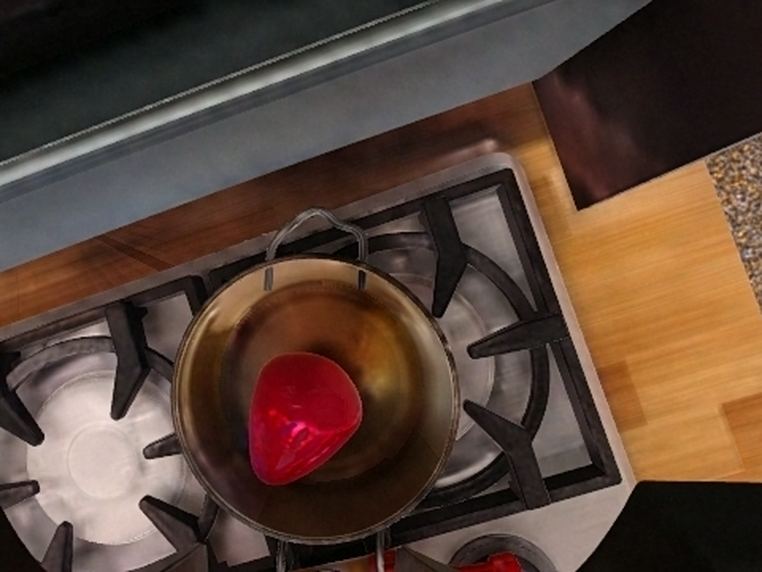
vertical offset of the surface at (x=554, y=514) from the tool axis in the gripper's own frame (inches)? The gripper's vertical error to the surface at (x=554, y=514), expressed in its own frame, is 2.0 in down.
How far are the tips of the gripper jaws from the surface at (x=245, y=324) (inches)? The Euclidean distance from the gripper fingertips to the surface at (x=245, y=324) is 3.7 in.
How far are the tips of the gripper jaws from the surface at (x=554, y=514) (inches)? The Euclidean distance from the gripper fingertips to the surface at (x=554, y=514) is 5.2 in.
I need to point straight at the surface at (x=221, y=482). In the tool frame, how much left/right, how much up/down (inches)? Aligning the claw with the surface at (x=221, y=482) in the gripper's frame takes 1.1 in left and 0.5 in down.
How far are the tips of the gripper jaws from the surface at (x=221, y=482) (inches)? The Euclidean distance from the gripper fingertips to the surface at (x=221, y=482) is 2.1 in.
